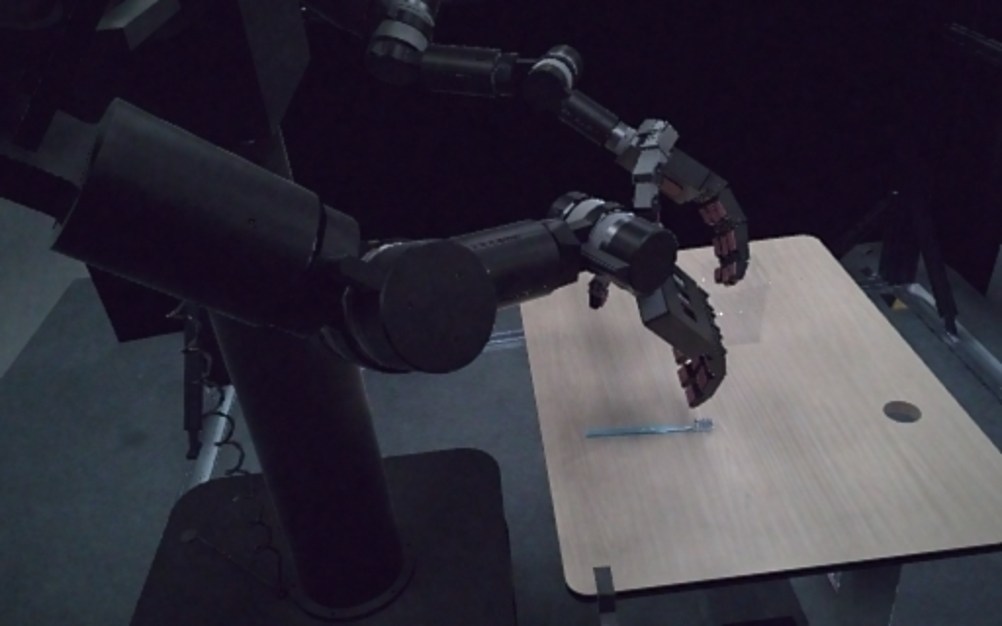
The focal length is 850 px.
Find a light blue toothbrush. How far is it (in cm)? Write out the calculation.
Location: (699, 425)
Endpoints: (585, 431), (711, 424)
Size in pixels = sqrt((711 - 585)^2 + (431 - 424)^2) = 126 px
Real size ≈ 18.1 cm
Distance from the camera = focal length * real size / size in pixels = 850 * 18.1 / 126 = 122.1 cm
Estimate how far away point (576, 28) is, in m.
2.393
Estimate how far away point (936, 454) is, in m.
1.136
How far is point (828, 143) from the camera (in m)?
2.597
